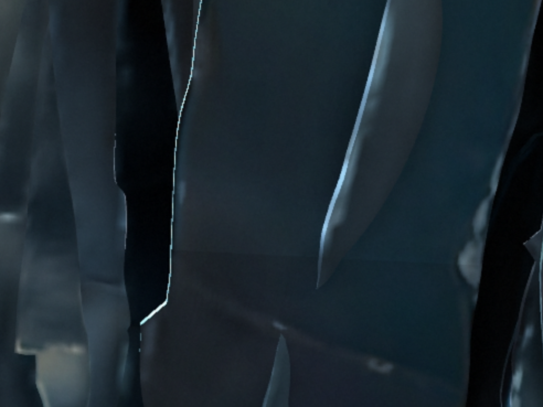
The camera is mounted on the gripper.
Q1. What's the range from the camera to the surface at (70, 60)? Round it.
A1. Measured from the camera, the surface at (70, 60) is 0.18 m away.

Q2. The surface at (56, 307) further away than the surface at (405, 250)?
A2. yes

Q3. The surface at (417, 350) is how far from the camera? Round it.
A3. The surface at (417, 350) appears at a camera distance of 0.17 m.

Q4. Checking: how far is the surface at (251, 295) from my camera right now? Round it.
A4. The estimated depth of the surface at (251, 295) from the camera is 0.16 m.

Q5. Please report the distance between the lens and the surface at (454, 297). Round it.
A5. From the look of it, the surface at (454, 297) is 0.16 m from the camera.

